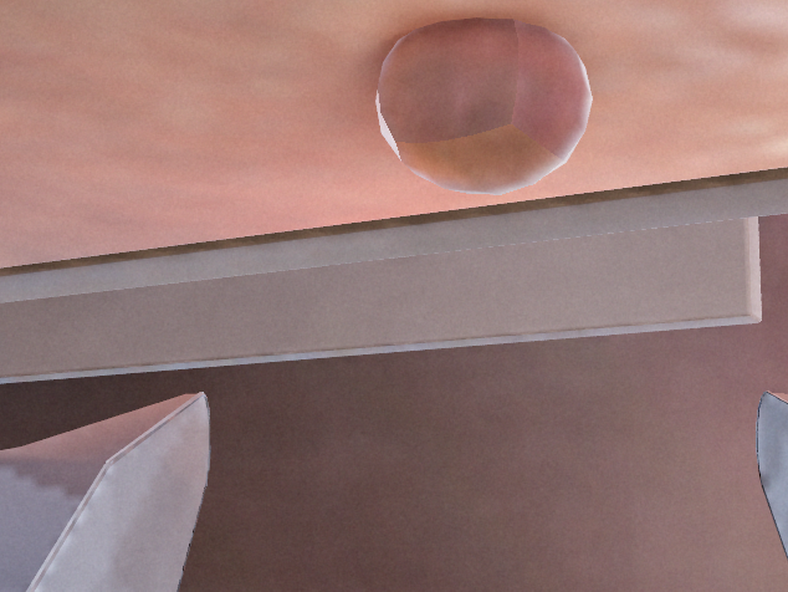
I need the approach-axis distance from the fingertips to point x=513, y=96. About 7.7 centimetres
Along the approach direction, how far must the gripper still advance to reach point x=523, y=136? About 7.9 centimetres
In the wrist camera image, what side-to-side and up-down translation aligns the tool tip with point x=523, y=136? Right 0.7 centimetres, then up 1.2 centimetres
